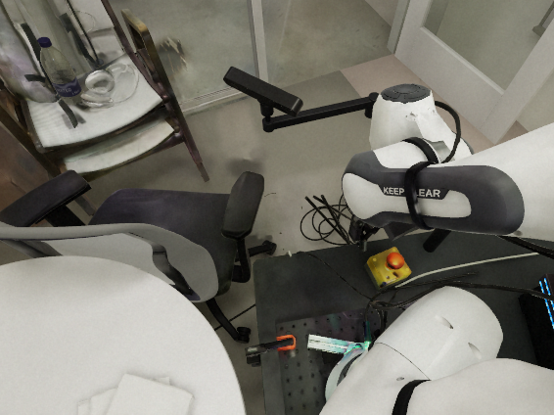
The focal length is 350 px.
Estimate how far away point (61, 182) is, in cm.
106.8
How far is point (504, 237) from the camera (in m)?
0.339
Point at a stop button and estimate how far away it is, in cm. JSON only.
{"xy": [383, 274], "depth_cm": 79.1}
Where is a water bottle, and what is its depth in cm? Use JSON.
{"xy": [70, 95], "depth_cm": 127.4}
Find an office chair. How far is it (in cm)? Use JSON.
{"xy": [206, 242], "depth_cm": 115.9}
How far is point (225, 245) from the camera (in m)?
1.152
